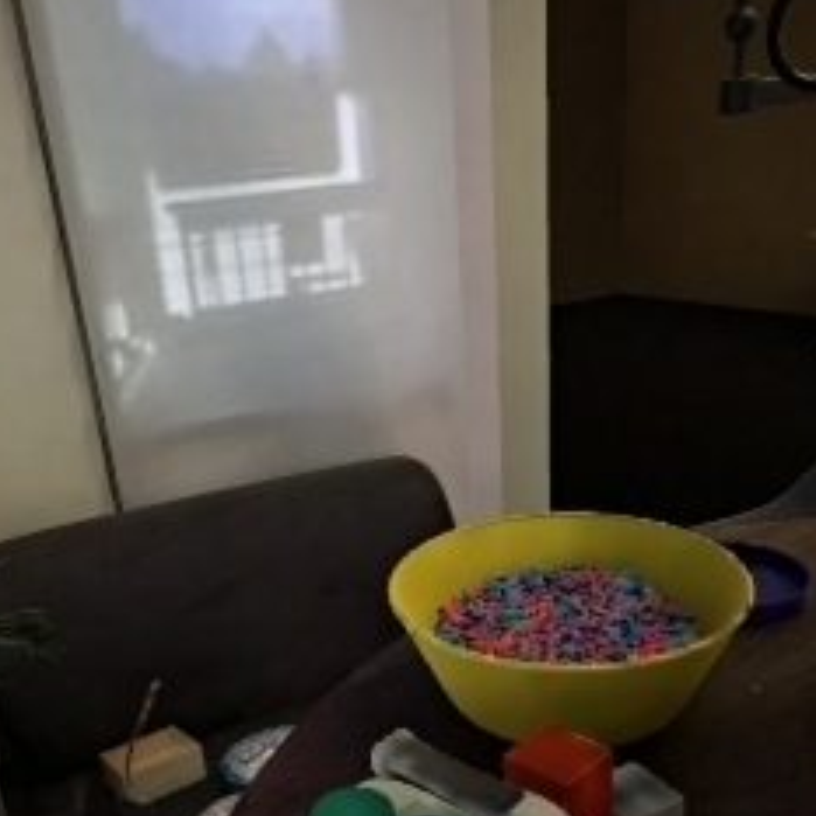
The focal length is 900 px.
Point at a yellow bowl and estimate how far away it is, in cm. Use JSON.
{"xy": [583, 709], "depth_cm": 39.3}
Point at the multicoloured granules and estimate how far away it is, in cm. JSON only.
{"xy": [478, 625], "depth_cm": 49.1}
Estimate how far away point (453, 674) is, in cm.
41.6
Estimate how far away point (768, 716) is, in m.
0.439
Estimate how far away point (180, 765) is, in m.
1.496
